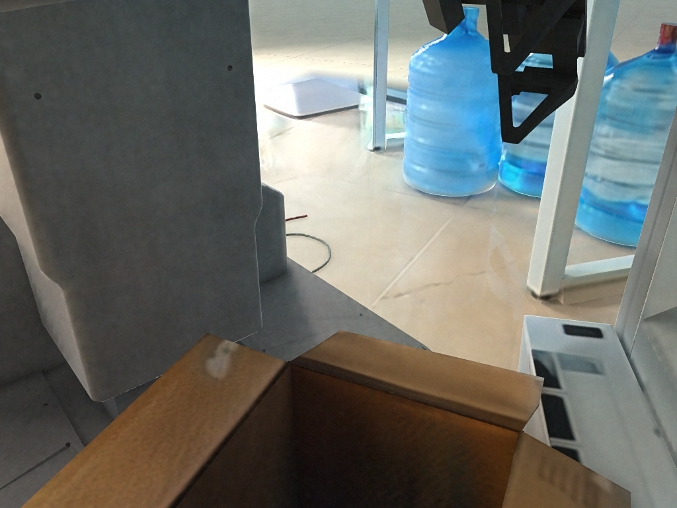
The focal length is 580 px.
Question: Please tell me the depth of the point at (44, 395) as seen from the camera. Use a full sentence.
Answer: The estimated depth of the point at (44, 395) from the camera is 57.2 cm.

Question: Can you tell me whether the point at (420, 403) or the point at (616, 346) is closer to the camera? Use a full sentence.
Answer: Out of the point at (420, 403) and the point at (616, 346), closest to the camera is the point at (420, 403).

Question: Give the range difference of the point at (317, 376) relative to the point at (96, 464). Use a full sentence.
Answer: Seen from the camera, the point at (317, 376) lies further off than the point at (96, 464) by about 7.8 cm.

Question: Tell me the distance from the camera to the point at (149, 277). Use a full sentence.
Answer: The scene depth at the point at (149, 277) is 45.4 cm.

